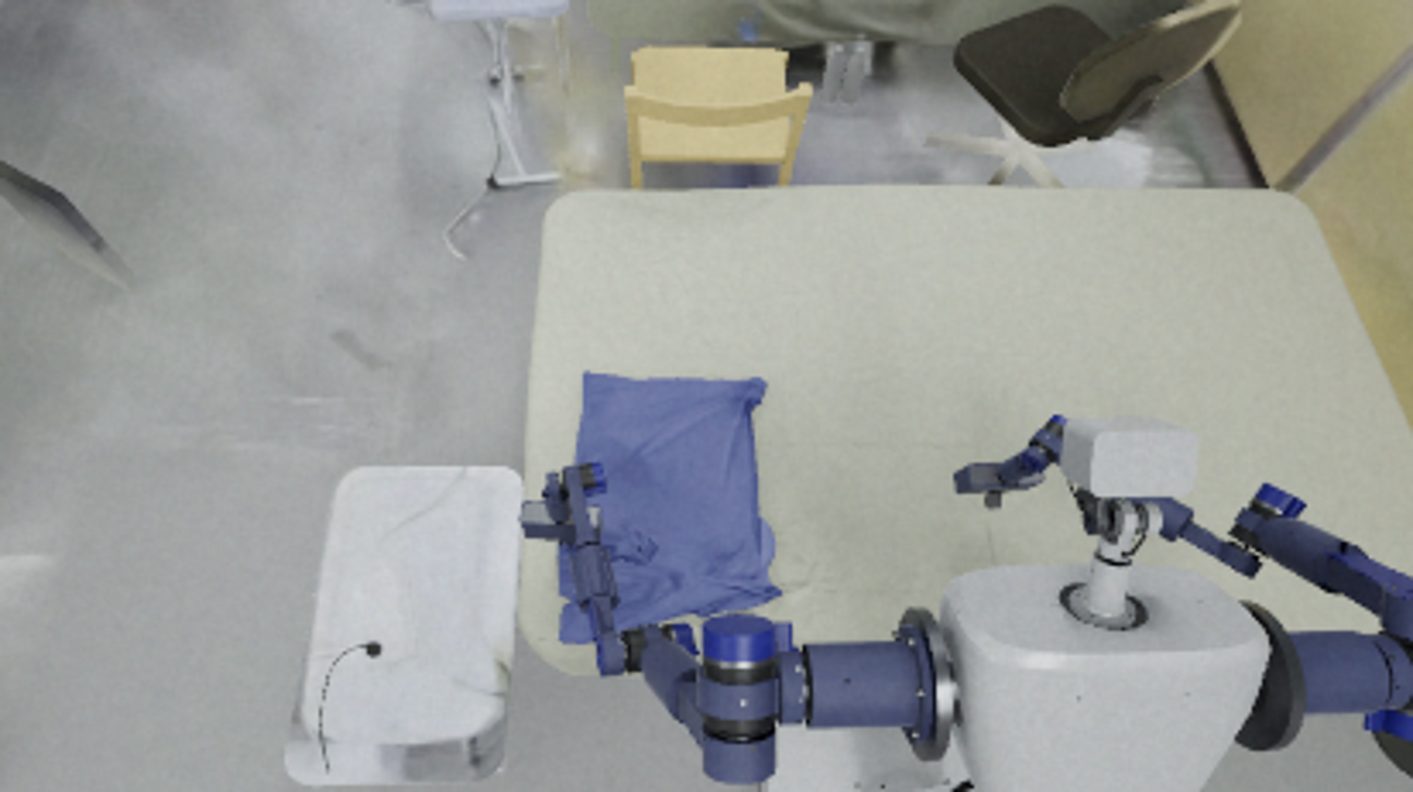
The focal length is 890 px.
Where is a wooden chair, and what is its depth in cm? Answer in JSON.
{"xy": [735, 97], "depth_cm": 257.2}
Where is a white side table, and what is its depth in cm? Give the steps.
Location: (454, 728)
Edge pixels: (394, 784), (417, 466)
Span in pixels = √((417 − 394)² + (784 − 466)²) = 319 px
Real span ≈ 68.2 cm
Depth = focal length × real span ÷ span in pixels = 890 × 68.2 ÷ 319 = 190.3 cm
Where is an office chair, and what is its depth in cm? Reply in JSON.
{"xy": [1040, 97], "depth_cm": 259.7}
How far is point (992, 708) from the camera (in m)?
0.93
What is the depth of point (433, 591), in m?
1.95
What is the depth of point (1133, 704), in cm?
92.1
